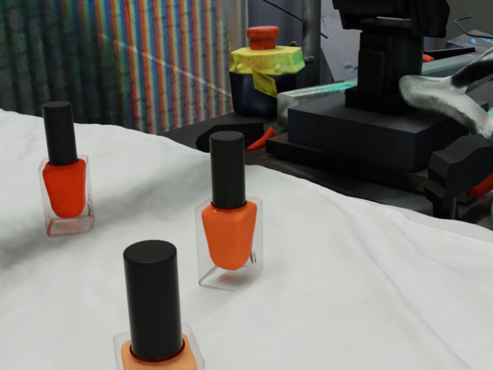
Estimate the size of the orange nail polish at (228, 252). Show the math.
True size ≈ 4.3 cm
Edges: (228, 207), (229, 290)
Apparent size = √((229 - 228)² + (290 - 207)²) = 83 px
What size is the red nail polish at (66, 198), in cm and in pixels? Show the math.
True size ≈ 4.4 cm
Edges: (63, 164), (70, 235)
Apparent size = √((70 - 63)² + (235 - 164)²) = 71 px
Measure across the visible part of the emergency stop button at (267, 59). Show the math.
True size ≈ 11.3 cm
Edges: (264, 117), (270, 26)
Apparent size = √((270 - 264)² + (117 - 26)²) = 91 px
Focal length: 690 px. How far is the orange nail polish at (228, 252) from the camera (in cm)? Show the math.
Depth = focal length · true size / apparent size = 690 · 4.3 / 83 = 35.7 cm
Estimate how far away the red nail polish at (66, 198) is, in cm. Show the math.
Depth = focal length · true size / apparent size = 690 · 4.4 / 71 = 42.8 cm
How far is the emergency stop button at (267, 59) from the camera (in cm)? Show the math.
Depth = focal length · true size / apparent size = 690 · 11.3 / 91 = 85.7 cm
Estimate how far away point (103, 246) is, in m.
0.394
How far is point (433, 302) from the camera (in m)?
0.341
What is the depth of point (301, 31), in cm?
208.9
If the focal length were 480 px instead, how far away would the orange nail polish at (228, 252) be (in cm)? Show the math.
Depth = focal length · true size / apparent size = 480 · 4.3 / 83 = 24.9 cm
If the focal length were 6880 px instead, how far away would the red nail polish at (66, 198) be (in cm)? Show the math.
Depth = focal length · true size / apparent size = 6880 · 4.4 / 71 = 426.4 cm
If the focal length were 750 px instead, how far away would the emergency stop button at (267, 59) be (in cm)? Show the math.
Depth = focal length · true size / apparent size = 750 · 11.3 / 91 = 93.1 cm
